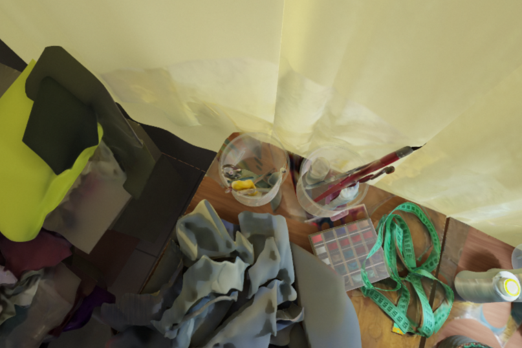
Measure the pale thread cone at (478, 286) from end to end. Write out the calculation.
True span ≈ 11.3 cm
Edges: (454, 286), (520, 287)
Apparent span = √((520 - 454)² + (287 - 286)²) = 66 px
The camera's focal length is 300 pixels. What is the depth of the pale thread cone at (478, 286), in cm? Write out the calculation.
Depth = focal length · true span / apparent span = 300 · 11.3 / 66 = 51.4 cm
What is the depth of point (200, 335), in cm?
44.0
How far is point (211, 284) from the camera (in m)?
0.414
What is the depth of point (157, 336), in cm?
48.1
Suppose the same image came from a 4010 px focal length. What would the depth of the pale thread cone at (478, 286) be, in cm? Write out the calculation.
Depth = focal length · true span / apparent span = 4010 · 11.3 / 66 = 686.6 cm
